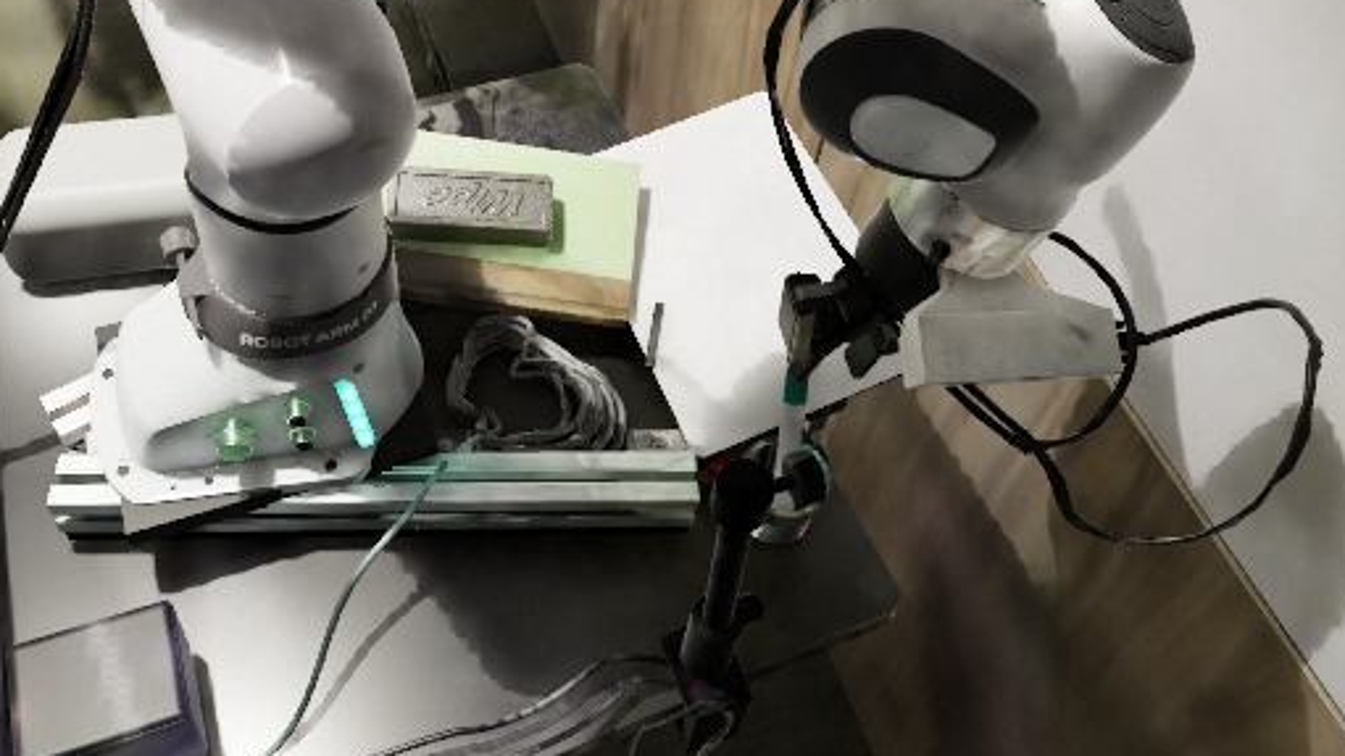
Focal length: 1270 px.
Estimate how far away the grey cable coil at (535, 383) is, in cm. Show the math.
Real size ~ 12.4 cm
Opposite edges: (448, 383), (610, 383)
Size in pixels = 610 - 448 = 162 px
Distance = focal length * real size / size in pixels = 1270 * 12.4 / 162 = 97.2 cm
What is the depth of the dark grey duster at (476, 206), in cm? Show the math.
Real size ~ 12.4 cm
Opposite edges: (387, 202), (552, 210)
Size in pixels = sqrt((552 - 387)**2 + (210 - 202)**2) = 165 px
Distance = focal length * real size / size in pixels = 1270 * 12.4 / 165 = 95.4 cm
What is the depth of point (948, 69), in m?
0.575
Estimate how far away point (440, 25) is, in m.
2.523
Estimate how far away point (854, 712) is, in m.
1.705
